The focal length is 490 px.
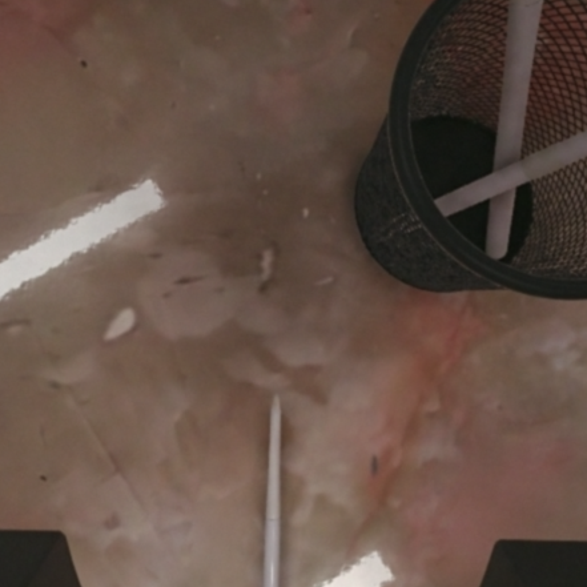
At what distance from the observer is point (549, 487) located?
0.211 meters

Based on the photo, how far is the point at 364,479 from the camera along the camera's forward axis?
209 mm

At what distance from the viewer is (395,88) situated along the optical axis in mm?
119

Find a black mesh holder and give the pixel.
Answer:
(438, 167)

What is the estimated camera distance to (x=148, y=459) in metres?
0.206

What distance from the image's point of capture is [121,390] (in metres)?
0.207

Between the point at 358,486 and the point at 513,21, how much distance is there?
17.5 cm

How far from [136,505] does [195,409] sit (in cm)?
4.8

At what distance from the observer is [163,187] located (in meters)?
0.211

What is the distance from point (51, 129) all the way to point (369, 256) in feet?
0.491

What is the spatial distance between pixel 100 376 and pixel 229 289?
0.067 m

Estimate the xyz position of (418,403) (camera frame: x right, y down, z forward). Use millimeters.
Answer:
(54, 48, 211)

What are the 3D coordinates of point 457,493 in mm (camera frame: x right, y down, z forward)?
(70, 86, 210)

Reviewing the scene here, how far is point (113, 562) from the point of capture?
20.4 centimetres

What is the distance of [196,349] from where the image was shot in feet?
0.685
